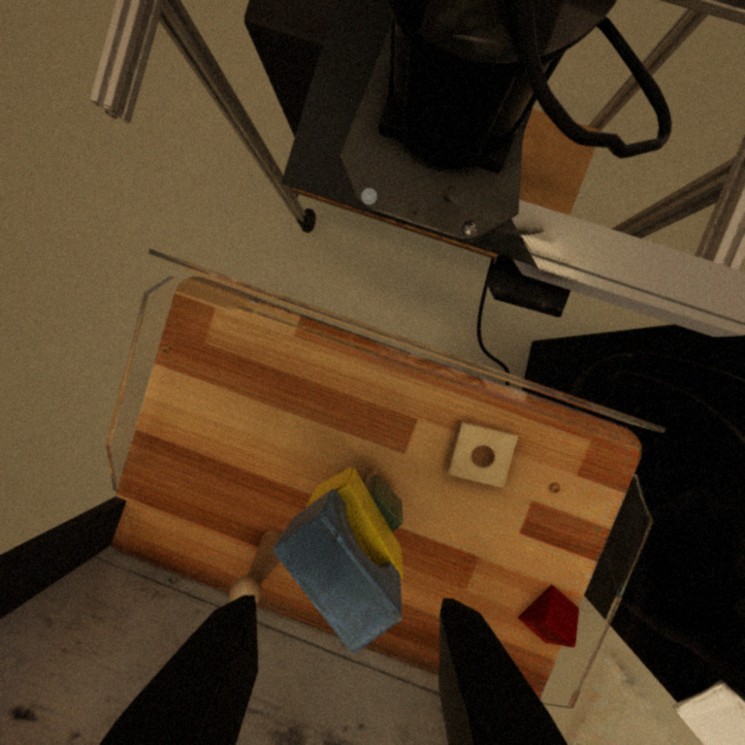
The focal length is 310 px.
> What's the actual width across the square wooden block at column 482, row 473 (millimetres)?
45 mm
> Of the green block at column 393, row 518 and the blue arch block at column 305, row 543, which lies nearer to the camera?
the blue arch block
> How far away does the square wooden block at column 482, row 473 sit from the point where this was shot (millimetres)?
236 mm
